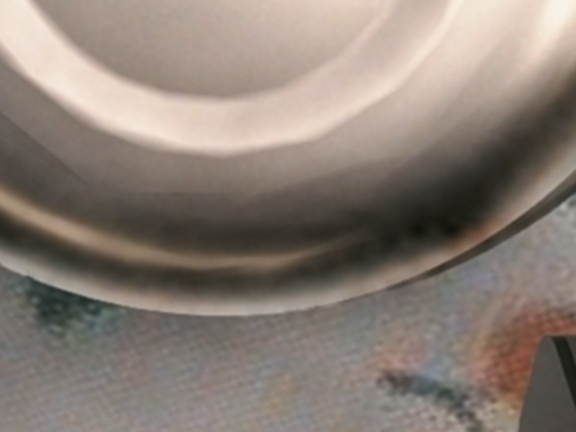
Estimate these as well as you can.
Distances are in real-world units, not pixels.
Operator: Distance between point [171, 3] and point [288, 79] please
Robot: 0.5 in.
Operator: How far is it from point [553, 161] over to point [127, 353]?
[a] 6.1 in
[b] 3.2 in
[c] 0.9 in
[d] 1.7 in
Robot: b
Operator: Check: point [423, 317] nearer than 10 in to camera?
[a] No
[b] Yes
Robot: b
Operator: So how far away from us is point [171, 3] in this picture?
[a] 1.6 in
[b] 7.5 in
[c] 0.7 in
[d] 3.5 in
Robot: d
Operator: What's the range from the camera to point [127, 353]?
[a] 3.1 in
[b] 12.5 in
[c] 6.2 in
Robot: c
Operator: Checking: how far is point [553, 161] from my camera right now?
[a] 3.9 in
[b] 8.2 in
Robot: a
